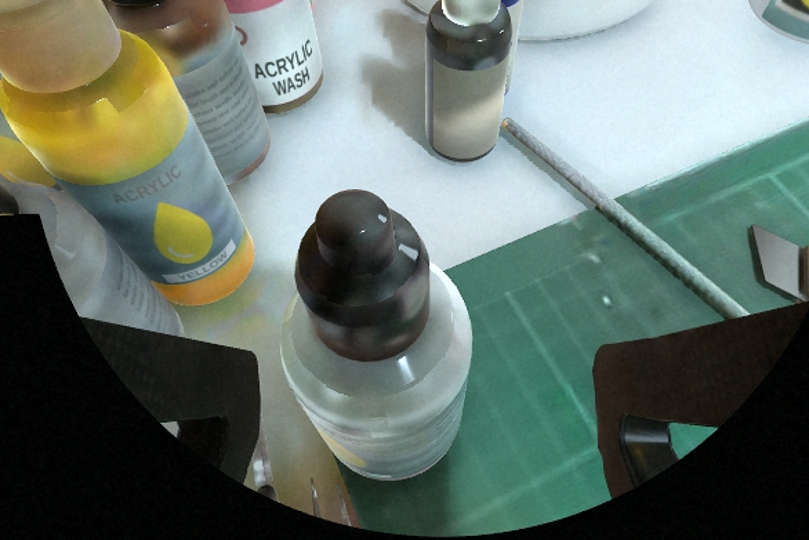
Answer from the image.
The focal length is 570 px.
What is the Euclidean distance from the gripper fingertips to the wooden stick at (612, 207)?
The gap is 11 cm.
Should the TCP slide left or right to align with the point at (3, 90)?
Confirmed: left.
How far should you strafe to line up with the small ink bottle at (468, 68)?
Just about 1 cm to the right.
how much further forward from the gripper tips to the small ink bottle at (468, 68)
About 8 cm along the axis.
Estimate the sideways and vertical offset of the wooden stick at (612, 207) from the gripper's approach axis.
To center the wooden stick at (612, 207) on the tool axis, the gripper moves 6 cm to the right and 2 cm up.
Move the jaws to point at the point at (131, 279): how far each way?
The move is 7 cm to the left and 1 cm up.
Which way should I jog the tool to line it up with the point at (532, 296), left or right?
The answer is right.
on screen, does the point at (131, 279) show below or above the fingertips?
The point at (131, 279) appears above the fingertips in the image.
